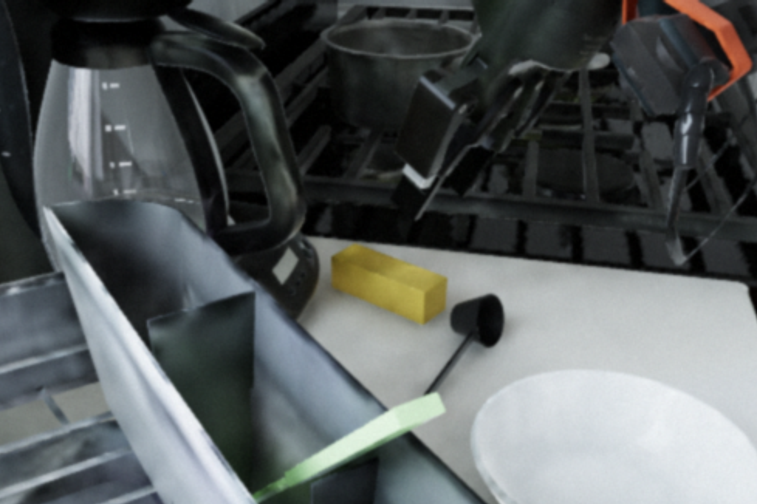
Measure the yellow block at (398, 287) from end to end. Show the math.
True size: about 8.9 cm
Endpoints: (331, 262), (445, 305)
Size in pixels = sqrt((445 - 331)^2 + (305 - 262)^2) = 122 px
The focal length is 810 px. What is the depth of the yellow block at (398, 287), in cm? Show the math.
Distance = focal length * true size / size in pixels = 810 * 8.9 / 122 = 59.1 cm
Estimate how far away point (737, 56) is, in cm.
36.2
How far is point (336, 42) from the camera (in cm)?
82.4
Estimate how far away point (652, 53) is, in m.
0.350
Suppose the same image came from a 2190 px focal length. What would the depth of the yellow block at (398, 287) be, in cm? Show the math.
Distance = focal length * true size / size in pixels = 2190 * 8.9 / 122 = 159.8 cm
